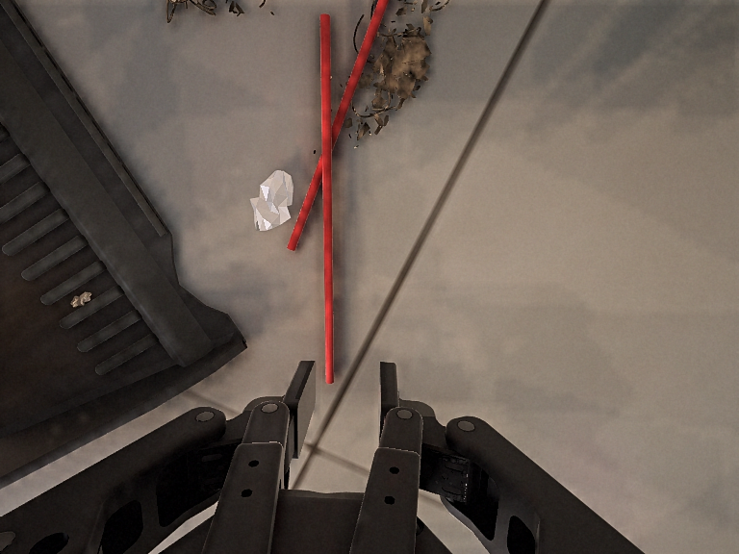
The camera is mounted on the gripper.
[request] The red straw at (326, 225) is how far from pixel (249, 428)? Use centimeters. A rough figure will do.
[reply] 13 centimeters
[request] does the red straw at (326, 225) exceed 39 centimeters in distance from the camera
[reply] No
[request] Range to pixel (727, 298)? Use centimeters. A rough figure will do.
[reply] 23 centimeters
